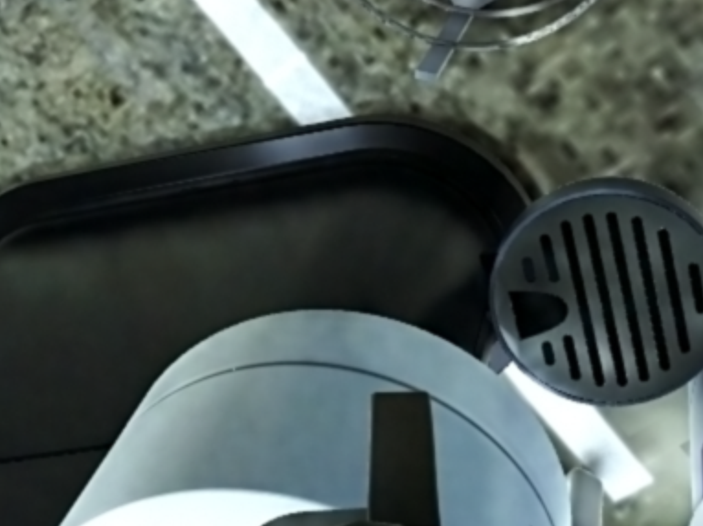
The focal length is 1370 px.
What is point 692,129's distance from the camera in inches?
21.81

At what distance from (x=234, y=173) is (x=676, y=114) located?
18.7cm

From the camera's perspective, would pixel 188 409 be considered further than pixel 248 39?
No

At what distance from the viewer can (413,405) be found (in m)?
0.157

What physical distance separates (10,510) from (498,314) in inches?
8.46

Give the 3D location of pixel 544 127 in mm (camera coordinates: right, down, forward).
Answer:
(80, -56, 566)

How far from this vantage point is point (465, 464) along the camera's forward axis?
34.3 centimetres

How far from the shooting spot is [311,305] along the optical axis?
0.446m

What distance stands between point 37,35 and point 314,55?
0.123m

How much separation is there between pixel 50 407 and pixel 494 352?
0.235 metres

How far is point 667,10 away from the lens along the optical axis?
53.7 centimetres

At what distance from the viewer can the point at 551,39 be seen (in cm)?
55.1

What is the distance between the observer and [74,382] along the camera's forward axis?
0.436 metres

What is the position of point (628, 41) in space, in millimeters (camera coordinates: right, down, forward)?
(111, -89, 545)

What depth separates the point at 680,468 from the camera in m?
0.619

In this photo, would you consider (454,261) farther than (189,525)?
Yes

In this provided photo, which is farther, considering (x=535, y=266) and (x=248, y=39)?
(x=248, y=39)
